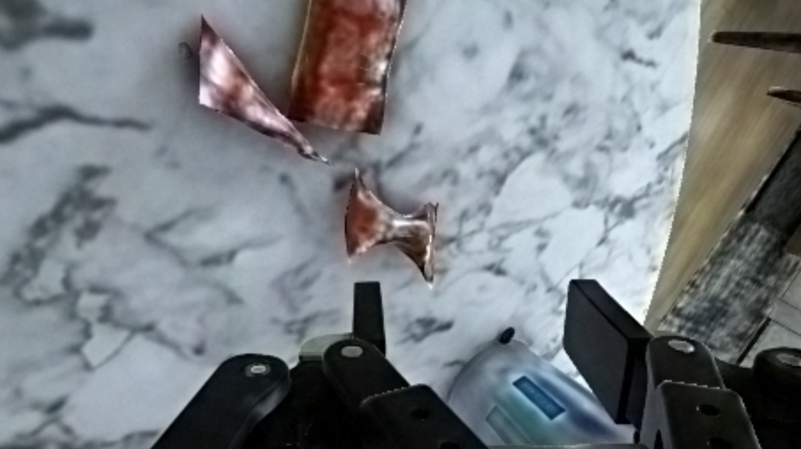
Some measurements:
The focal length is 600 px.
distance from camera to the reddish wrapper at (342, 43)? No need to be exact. 0.21m.
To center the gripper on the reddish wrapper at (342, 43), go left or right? Left.
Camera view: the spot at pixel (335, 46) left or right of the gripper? Left.
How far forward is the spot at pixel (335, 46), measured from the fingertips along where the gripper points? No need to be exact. 0.06m.
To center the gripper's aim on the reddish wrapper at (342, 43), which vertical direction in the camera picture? Up.
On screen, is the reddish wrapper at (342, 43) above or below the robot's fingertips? Above.
